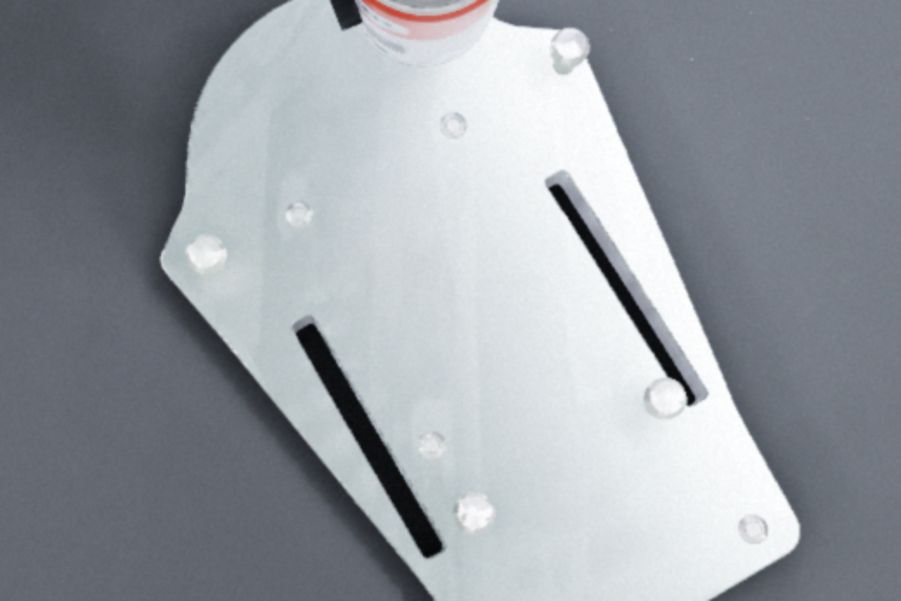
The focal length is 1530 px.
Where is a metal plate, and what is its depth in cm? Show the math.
Location: (562, 555)
Edge pixels: (291, 424), (651, 209)
Size in the image = √((651 - 291)² + (424 - 209)²) = 419 px
Physical size ≈ 15.9 cm
Distance = focal length · physical size / size in the image = 1530 · 15.9 / 419 = 58.1 cm
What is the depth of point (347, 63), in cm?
60.5
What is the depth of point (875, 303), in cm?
59.0
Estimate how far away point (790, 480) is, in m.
0.57
